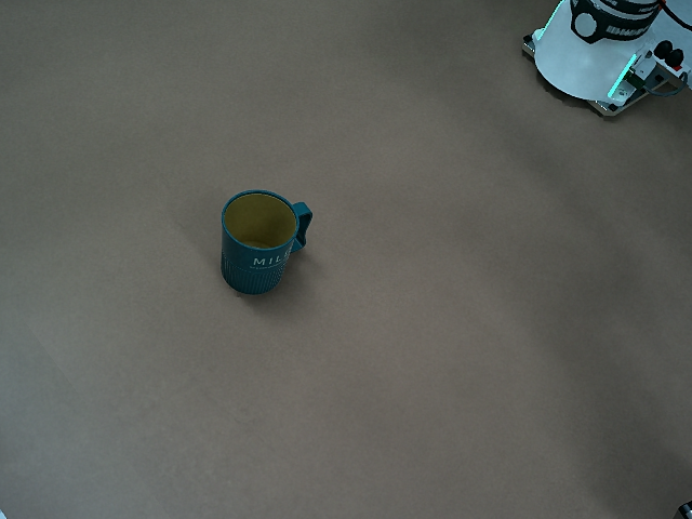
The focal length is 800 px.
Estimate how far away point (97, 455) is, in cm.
78.1
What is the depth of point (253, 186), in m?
1.025
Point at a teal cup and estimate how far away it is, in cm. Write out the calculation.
Location: (270, 237)
Edges: (247, 293), (272, 192)
Span in the image = √((272 - 247)² + (293 - 192)²) = 104 px
True span ≈ 12.0 cm
Distance = focal length × true span / span in the image = 800 × 12.0 / 104 = 92.3 cm
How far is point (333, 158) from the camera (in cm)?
108.3
